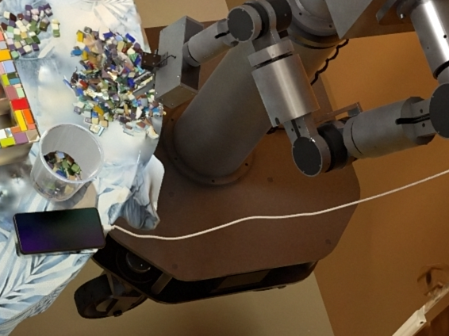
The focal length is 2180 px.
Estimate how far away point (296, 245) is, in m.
4.45
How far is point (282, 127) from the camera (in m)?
4.58
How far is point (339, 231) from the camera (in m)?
4.50
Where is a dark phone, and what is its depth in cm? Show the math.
Pixel: (64, 229)
Opposite edges: (15, 234), (102, 227)
Span in the image = √((102 − 15)² + (234 − 227)²) = 87 px
Actual span ≈ 16.0 cm
Distance = focal length × actual span / span in the image = 2180 × 16.0 / 87 = 400.9 cm
